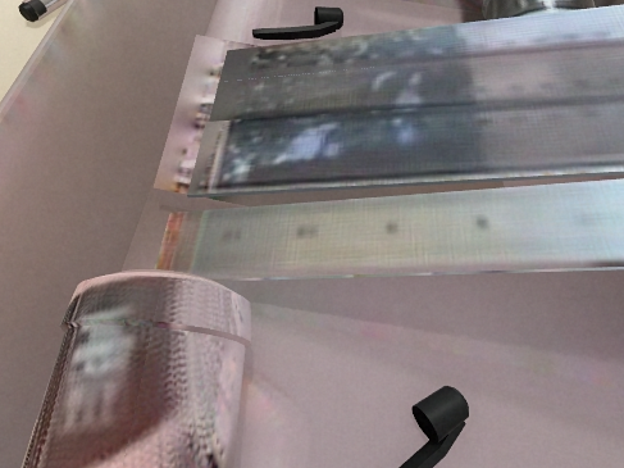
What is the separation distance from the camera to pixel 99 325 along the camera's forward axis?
98 mm

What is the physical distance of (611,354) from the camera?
0.476 feet

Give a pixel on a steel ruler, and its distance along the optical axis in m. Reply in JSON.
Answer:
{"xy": [581, 217], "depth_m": 0.117}

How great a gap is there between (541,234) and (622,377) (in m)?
0.069

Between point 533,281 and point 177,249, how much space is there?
0.134 m

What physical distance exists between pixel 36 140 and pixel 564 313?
0.591 ft

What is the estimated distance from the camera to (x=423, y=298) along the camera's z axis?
0.149 m

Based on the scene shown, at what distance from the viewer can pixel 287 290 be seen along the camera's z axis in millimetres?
145

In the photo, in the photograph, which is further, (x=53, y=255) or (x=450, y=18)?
(x=450, y=18)

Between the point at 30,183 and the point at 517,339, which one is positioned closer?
the point at 30,183

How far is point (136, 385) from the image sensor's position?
0.299 feet

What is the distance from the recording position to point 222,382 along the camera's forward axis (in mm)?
101

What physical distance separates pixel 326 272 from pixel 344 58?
93mm

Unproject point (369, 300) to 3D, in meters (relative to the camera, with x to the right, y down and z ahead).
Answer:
(0.021, 0.024, 0.146)

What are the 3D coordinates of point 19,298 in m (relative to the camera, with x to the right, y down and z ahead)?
(-0.073, 0.016, 0.102)

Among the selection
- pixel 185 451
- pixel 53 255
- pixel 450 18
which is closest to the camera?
pixel 185 451

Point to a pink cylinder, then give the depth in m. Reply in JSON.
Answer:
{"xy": [172, 350], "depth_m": 0.096}

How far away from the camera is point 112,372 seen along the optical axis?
0.092 meters

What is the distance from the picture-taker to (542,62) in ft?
0.473
